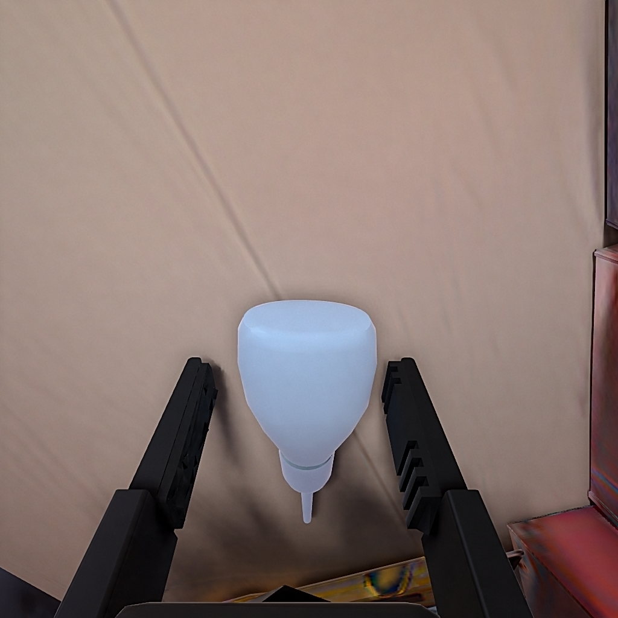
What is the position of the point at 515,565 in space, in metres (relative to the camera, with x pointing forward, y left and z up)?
(0.158, -0.093, -0.116)

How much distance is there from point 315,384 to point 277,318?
19 millimetres

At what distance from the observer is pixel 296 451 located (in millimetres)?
102

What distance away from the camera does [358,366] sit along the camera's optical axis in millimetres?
84

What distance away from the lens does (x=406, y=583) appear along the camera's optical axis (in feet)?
0.53

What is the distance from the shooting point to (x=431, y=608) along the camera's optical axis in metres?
0.18

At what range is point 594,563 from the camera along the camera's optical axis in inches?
5.11

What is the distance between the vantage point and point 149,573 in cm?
6.6

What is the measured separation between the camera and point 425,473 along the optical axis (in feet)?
0.23

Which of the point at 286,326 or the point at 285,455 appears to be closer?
the point at 286,326

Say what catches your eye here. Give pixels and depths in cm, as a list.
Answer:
- white glue bottle [321,367]: 8.2 cm

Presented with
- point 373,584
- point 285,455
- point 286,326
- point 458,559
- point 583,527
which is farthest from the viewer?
point 373,584

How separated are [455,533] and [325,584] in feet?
0.50

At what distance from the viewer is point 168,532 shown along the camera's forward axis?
0.07 meters

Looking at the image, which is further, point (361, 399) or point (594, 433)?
point (594, 433)

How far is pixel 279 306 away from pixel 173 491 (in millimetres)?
47

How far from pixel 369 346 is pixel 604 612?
0.13 m

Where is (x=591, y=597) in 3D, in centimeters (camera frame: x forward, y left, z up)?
(12.2, -9.9, -10.1)
